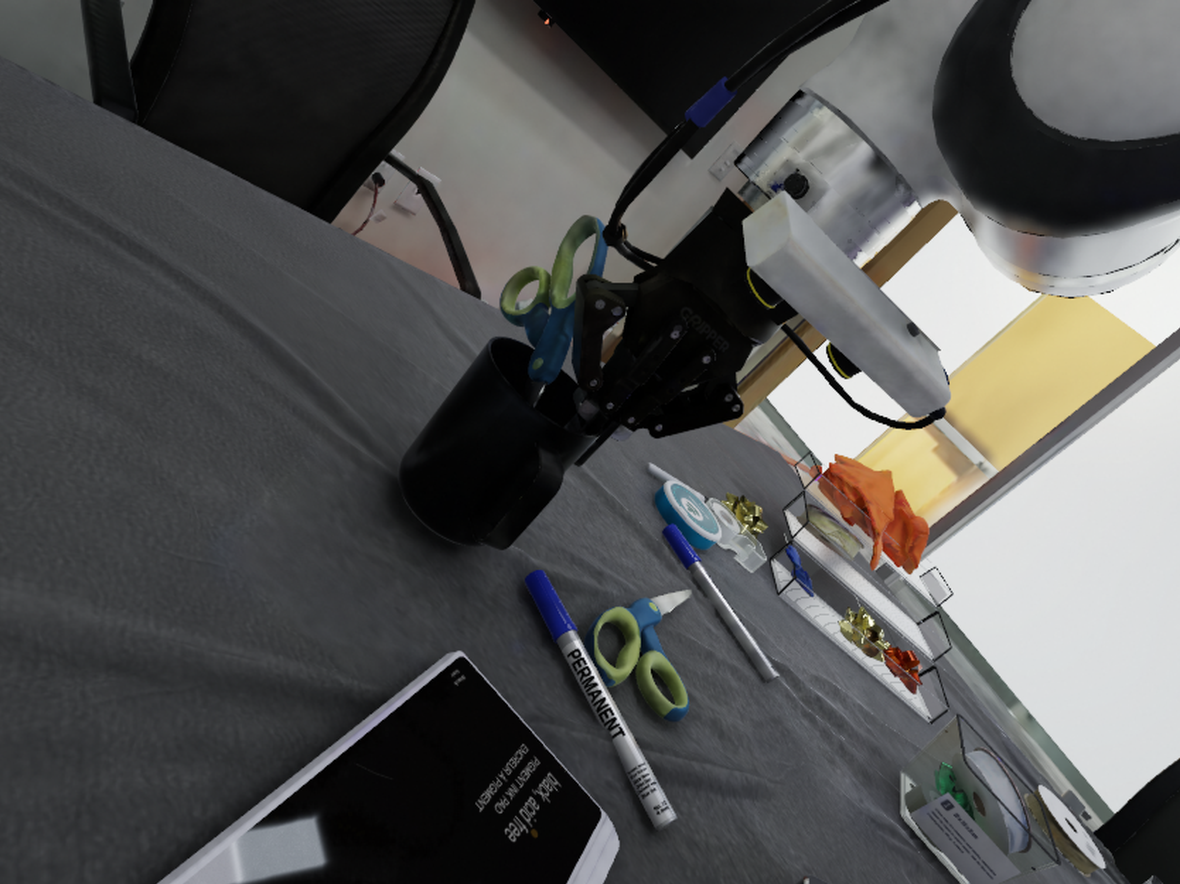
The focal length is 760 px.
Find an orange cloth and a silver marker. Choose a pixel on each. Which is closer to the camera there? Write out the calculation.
Orange cloth: pixel (880, 491), depth ≈ 95.2 cm
Silver marker: pixel (650, 792), depth ≈ 40.5 cm
Compare the depths: 40.5 < 95.2
Closer: silver marker
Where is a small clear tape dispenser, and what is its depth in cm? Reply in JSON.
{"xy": [750, 545], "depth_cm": 81.3}
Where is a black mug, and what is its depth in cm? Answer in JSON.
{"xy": [484, 477], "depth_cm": 41.4}
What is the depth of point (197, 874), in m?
0.220
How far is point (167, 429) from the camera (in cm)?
36.4
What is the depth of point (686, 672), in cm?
55.1
